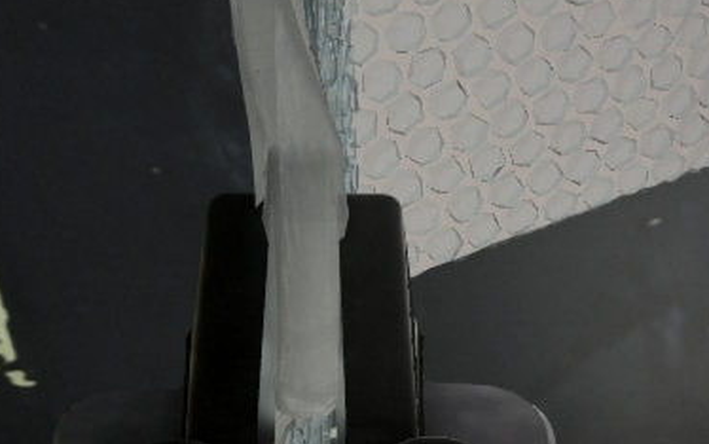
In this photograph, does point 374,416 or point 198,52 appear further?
point 198,52

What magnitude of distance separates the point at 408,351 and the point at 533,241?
0.915 feet

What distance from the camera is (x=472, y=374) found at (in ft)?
1.424

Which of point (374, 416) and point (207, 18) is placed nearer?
point (374, 416)

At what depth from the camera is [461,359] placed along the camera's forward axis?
430 mm

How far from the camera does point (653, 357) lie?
1.414 feet

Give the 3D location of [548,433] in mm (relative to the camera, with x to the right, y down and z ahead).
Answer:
(17, 19, 122)

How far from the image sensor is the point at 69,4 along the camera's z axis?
347mm

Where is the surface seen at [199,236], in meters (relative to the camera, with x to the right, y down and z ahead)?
(-0.045, 0.004, 0.396)

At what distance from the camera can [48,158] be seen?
0.378 meters

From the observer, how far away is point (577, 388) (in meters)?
0.439

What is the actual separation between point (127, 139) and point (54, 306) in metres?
0.068

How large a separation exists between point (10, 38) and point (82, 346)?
0.111 metres

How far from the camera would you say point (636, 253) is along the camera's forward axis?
40.4 centimetres

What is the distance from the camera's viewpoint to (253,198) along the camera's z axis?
5.66 inches

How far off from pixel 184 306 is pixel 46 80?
0.088 m

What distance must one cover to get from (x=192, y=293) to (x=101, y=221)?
3.7 centimetres

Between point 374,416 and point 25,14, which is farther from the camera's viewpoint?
point 25,14

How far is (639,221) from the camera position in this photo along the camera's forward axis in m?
0.396

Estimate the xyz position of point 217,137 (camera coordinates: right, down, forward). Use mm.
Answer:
(-38, -23, 374)
